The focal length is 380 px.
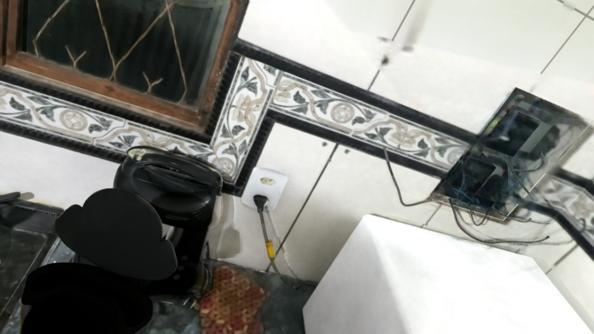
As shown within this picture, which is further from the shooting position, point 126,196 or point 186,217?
point 186,217

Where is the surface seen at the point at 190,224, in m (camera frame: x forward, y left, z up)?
(0.827, 0.230, -0.123)

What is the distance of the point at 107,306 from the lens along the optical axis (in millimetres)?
570

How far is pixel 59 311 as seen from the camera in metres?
0.566

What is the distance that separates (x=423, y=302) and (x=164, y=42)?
69.1cm

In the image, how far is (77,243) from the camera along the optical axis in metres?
0.589

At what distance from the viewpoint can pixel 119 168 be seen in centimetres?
77.9

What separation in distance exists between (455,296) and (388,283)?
0.465ft

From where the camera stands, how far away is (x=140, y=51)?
764 millimetres

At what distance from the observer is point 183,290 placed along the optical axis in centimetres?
89.8

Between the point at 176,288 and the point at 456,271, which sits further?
the point at 176,288

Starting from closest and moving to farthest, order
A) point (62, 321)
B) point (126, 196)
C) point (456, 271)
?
point (126, 196) → point (62, 321) → point (456, 271)

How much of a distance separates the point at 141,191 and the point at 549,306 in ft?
2.938

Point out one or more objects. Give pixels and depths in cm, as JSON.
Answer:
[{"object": "patterned mat", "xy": [238, 298], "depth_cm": 96.8}, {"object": "coffee maker", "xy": [87, 292], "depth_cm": 57.0}, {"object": "wall socket", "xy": [275, 182], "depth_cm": 90.9}]

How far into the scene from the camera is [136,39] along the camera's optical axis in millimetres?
750

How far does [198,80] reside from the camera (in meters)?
0.809

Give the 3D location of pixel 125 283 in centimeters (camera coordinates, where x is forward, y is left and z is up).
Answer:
(60.8, 27.2, -18.5)

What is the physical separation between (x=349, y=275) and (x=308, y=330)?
21.5 centimetres
